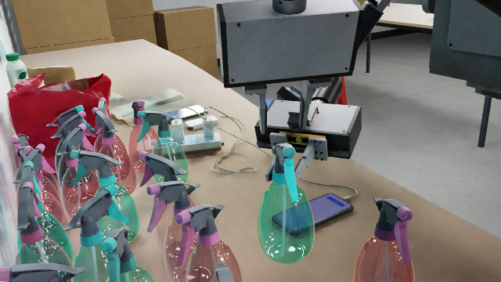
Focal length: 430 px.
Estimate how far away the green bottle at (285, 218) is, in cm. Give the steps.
True size ≈ 11.9 cm
Edges: (285, 184), (285, 263)
Size in the image = 263 - 184 = 79 px
Depth = focal length × true size / size in the image = 430 × 11.9 / 79 = 64.8 cm
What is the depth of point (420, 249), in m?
0.762
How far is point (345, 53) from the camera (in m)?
0.488
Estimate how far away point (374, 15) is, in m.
1.065
